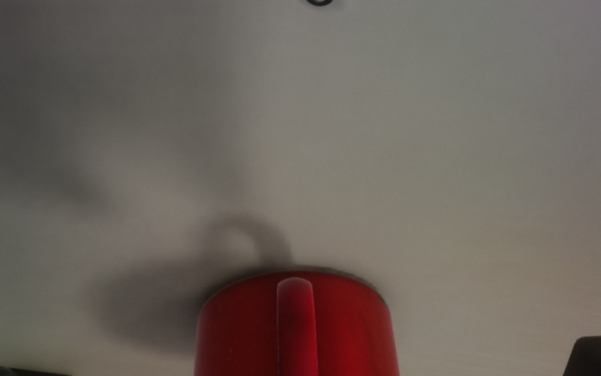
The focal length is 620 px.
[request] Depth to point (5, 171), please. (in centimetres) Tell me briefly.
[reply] Approximately 17.8 centimetres.
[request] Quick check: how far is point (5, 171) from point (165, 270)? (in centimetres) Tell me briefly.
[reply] Best guess: 6.9 centimetres.
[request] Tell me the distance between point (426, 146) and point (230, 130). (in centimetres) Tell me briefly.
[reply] Estimated: 5.6 centimetres.
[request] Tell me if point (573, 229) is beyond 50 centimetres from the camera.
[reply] no
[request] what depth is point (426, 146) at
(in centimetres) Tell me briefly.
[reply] Estimated at 17.7 centimetres.
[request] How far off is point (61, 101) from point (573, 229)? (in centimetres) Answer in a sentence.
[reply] My estimate is 16.9 centimetres.
